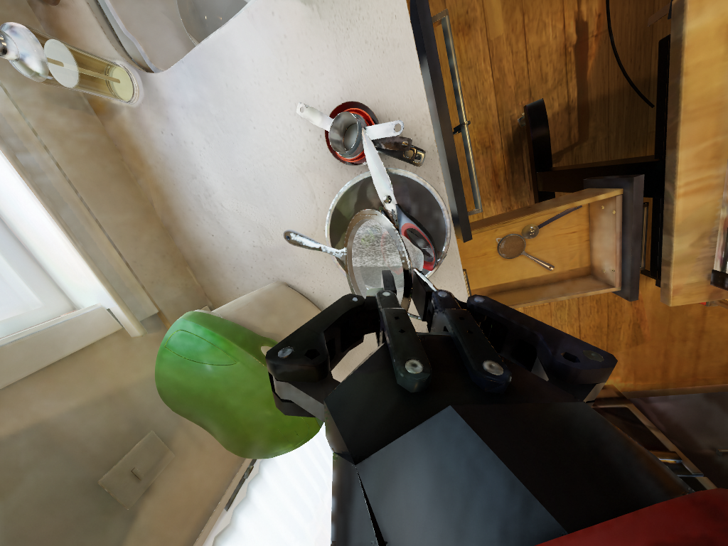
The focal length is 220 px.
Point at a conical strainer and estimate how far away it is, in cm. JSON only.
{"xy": [374, 243], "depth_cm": 21.8}
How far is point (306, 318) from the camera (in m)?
0.456
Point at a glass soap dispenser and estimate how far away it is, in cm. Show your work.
Location: (60, 59)
Edge pixels: (59, 87), (75, 47)
Size in the image = sqrt((75 - 59)**2 + (87 - 47)**2) = 43 px
Real size ~ 6.9 cm
Depth = focal length * real size / size in the image = 220 * 6.9 / 43 = 35.3 cm
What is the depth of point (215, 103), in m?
0.399
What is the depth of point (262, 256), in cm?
50.0
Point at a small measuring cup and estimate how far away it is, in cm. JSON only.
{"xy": [342, 129], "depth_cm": 34.7}
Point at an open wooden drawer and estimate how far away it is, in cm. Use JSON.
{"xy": [606, 217], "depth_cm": 55.1}
